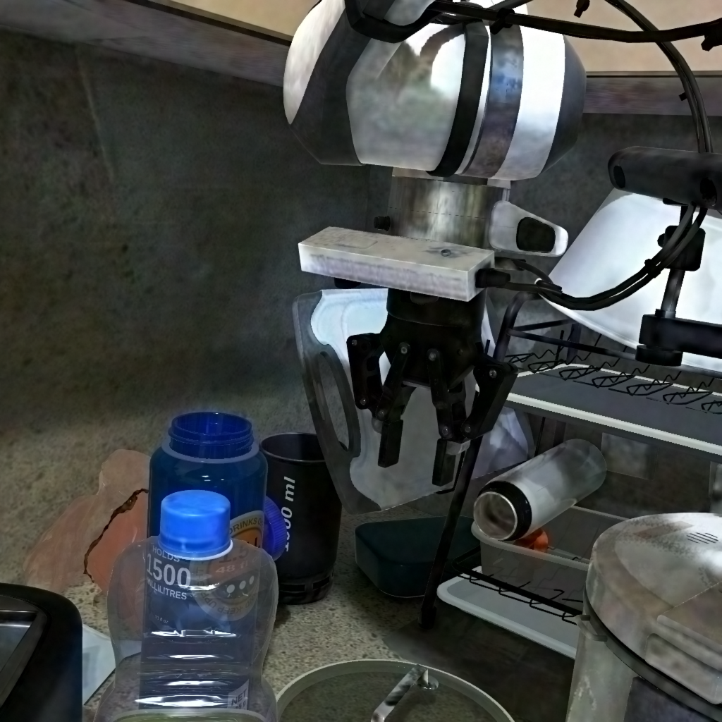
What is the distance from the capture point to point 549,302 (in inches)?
34.39

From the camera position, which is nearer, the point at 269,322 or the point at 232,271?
the point at 232,271

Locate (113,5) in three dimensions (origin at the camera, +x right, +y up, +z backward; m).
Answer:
(-0.187, 0.270, -0.630)

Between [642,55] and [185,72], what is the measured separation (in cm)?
51.0

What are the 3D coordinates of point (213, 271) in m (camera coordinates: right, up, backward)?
(-0.186, 0.113, -1.045)

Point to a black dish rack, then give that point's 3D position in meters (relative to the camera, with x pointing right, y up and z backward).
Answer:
(563,388), at (0.237, -0.033, -0.971)

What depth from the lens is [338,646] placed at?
86.5 centimetres

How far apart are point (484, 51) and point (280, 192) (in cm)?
67.3

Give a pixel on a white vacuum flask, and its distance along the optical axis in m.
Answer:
(569, 481), 0.956 m

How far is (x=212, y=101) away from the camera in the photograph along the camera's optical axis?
992 mm

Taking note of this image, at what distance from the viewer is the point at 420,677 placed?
0.752 meters

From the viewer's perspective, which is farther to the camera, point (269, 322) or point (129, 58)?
point (269, 322)

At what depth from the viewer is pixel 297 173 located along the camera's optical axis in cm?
112.9

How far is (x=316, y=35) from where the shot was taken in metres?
0.450

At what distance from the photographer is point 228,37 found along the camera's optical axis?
728mm

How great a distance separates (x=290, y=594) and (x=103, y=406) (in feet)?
0.991

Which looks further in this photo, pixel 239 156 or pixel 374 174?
pixel 374 174

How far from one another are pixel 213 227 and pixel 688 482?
65.7 cm

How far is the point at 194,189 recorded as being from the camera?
0.996 m
